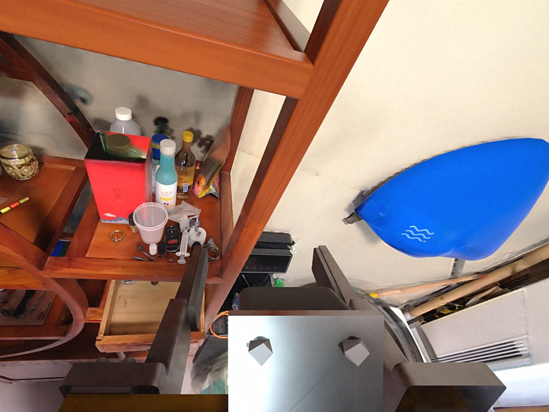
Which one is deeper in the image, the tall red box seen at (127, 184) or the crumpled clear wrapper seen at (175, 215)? the crumpled clear wrapper
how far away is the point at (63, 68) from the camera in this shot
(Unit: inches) Around 18.1 inches.
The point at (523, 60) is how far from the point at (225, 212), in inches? 30.7 inches
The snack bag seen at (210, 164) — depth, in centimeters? Somewhere near 52.6 centimeters.
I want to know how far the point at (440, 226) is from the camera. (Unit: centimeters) Roughly 91.2 centimeters.
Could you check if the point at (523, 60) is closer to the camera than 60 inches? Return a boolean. true
